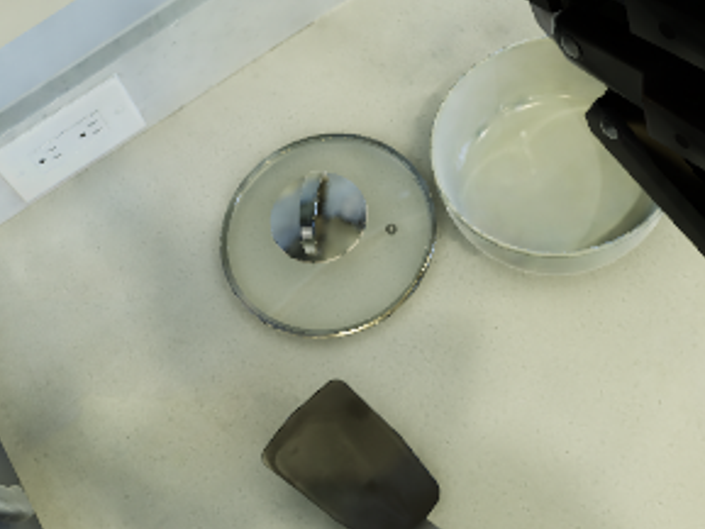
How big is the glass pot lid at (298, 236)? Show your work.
Real span ≈ 17.2 cm
Opposite edges: (219, 236), (436, 236)
Span in the image = 436 - 219 = 217 px
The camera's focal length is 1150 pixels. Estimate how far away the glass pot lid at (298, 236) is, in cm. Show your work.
Distance from the camera = focal length × real span / span in the image = 1150 × 17.2 / 217 = 91.2 cm
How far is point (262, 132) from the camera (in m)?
0.96
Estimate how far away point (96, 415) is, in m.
0.90
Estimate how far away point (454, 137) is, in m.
0.88
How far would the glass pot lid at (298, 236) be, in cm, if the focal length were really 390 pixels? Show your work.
Distance from the camera = focal length × real span / span in the image = 390 × 17.2 / 217 = 30.9 cm
